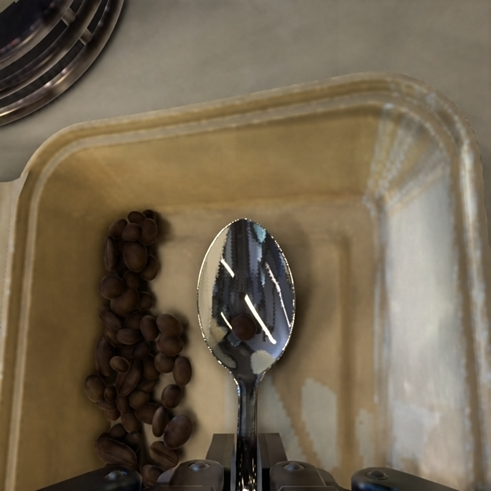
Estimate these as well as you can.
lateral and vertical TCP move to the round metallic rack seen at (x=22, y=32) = left 4 inches; up 6 inches
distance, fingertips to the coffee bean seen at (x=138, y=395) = 2 inches
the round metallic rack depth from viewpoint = 7 inches
